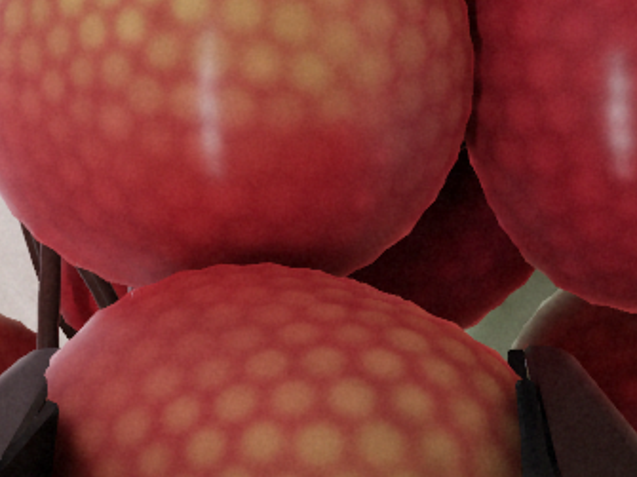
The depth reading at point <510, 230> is 13.6 cm.
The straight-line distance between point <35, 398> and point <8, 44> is 2.9 cm.
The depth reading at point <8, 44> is 12.2 cm.
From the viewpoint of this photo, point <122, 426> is 10.1 cm away.
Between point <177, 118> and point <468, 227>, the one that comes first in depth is point <177, 118>.
